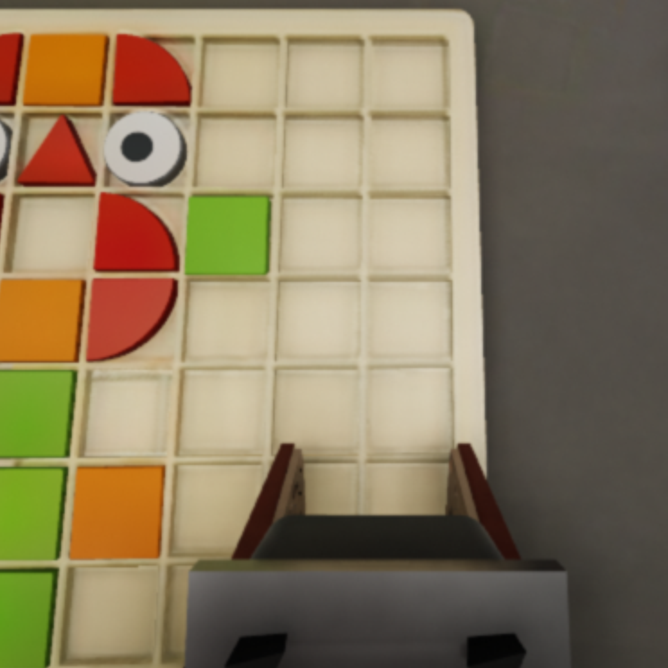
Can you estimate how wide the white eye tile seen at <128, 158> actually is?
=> My estimate is 2.7 centimeters.
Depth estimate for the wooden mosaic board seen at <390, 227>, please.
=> That's 15.5 centimeters.
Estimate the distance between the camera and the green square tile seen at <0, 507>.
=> Looks like 13.7 centimeters.
